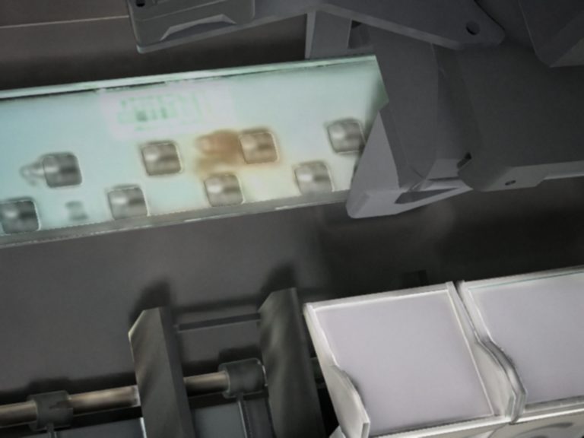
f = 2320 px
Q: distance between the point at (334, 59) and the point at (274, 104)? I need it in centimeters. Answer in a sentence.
It comes to 2.0 cm.

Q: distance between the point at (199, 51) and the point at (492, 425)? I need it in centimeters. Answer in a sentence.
It comes to 19.2 cm.

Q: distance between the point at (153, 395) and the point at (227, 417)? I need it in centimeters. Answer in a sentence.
It comes to 3.0 cm.

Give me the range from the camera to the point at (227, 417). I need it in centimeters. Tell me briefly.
Roughly 59.8 cm.

